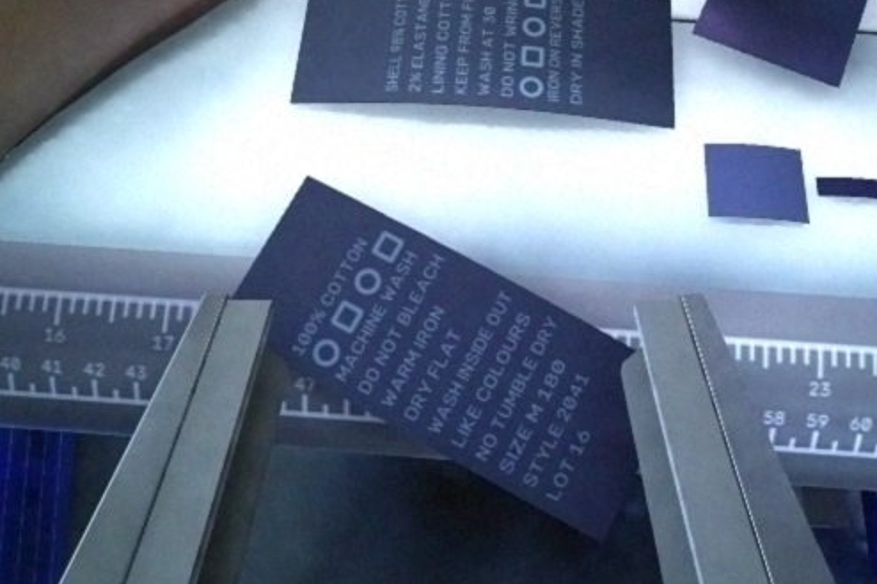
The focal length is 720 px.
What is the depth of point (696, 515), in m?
0.094
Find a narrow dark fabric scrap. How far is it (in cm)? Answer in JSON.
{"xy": [829, 183], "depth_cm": 17.6}
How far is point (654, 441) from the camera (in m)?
0.118
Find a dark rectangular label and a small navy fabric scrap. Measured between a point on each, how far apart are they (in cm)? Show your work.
Dark rectangular label: at (380, 325), depth ~ 15.9 cm
Small navy fabric scrap: at (766, 194), depth ~ 17.4 cm
Offset in the image plane ~ 9.6 cm
Depth offset = 17.4 - 15.9 = 1.5 cm
Total distance = sqrt(offset in the image plane**2 + depth offset**2) = sqrt(9.6**2 + 1.5**2) = 9.7 cm
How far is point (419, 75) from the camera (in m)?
0.182
